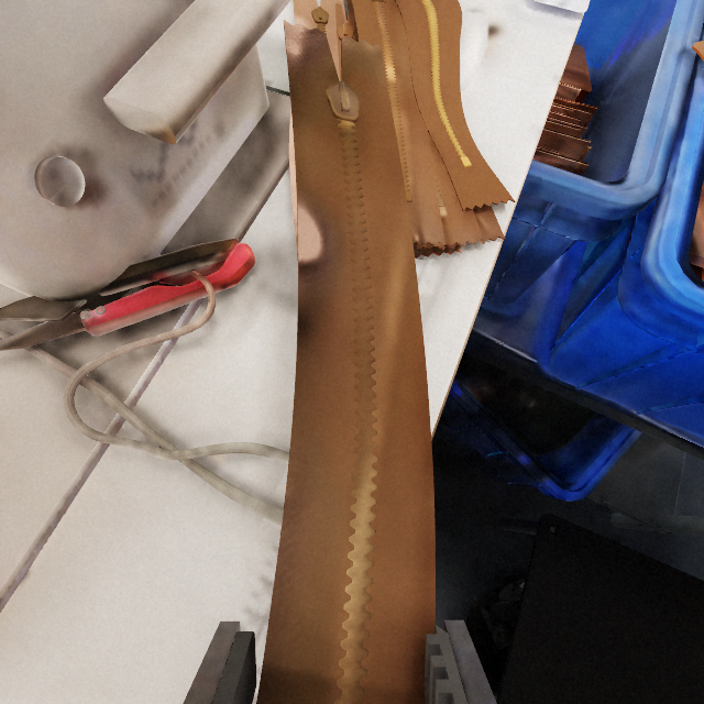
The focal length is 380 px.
Q: Let me know the depth of the red thread snips @ (233, 267).
A: 6 in
B: 3 in
A: A: 6 in
Q: I want to know how far the point at (634, 525) is from the camera.
A: 18 in
B: 30 in
A: B: 30 in
Q: please estimate depth for the point at (640, 184)
A: 11 in
B: 16 in
A: A: 11 in
Q: How much greater is the camera distance to the point at (688, 554) than to the grey cord @ (270, 512)?
A: 53 in
B: 107 in
C: 13 in
D: 27 in
A: D: 27 in
Q: How far off is the sewing machine reverse lever @ (212, 29) from the brown zipper @ (351, 248)?
A: 7 in
B: 4 in
A: B: 4 in
Q: For this image, determine the depth of the sewing machine reverse lever @ (212, 29).
A: 5 in
B: 9 in
A: A: 5 in
